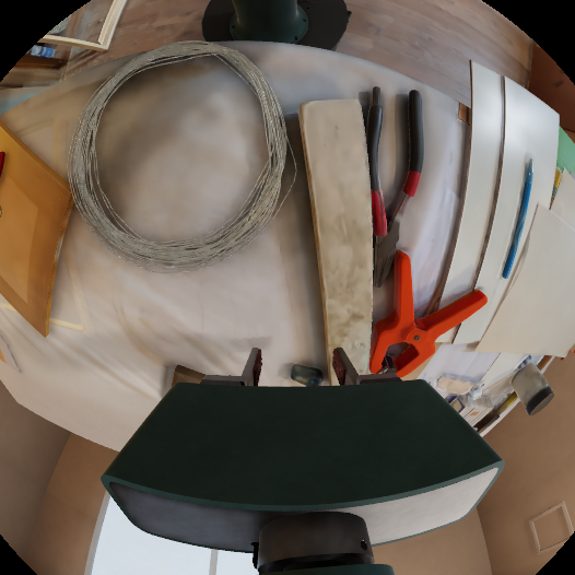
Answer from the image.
**Question:** What's the camera depth reading for the white board strips located at <473, 327>?
**Answer:** 250 mm

**Question:** What distance separates the orange spring clamp located at <461, 309> from the camera?
**Answer:** 217 mm

**Question:** Is the silver wire coil located at <173, 256> nearer than 100 mm to the camera or not? Write 1 for yes and 0 for no.
**Answer:** 0

**Question:** Can you tell how far the white paper sheets located at <526, 323> is from the camera?
**Answer:** 246 mm

**Question:** Depth of the wooden bar located at <341, 155> from the viewer?
**Answer:** 158 mm

**Question:** what is distance of pixel <43, 250> to the camera
**Answer:** 199 mm

**Question:** Tell me how far it is between pixel <266, 407> and the white paper sheets located at <526, 323>.
**Answer:** 385 mm

**Question:** Let me check the distance from pixel <201, 505> to the orange spring clamp located at <461, 309>.
**Answer:** 269 mm

